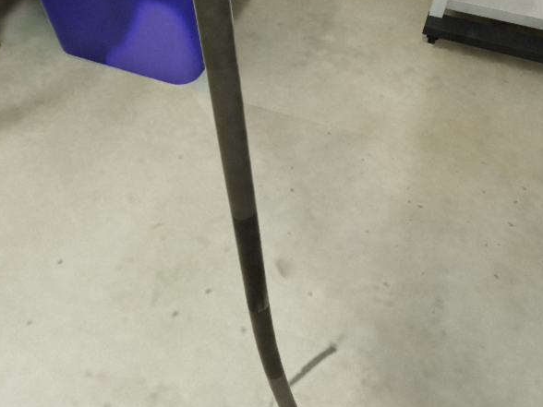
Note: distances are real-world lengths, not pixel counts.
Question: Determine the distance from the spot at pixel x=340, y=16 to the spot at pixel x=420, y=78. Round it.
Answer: Around 27 centimeters

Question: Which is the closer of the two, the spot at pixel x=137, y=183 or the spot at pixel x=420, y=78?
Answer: The spot at pixel x=137, y=183

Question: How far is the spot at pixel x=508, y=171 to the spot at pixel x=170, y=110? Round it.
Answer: Around 64 centimeters

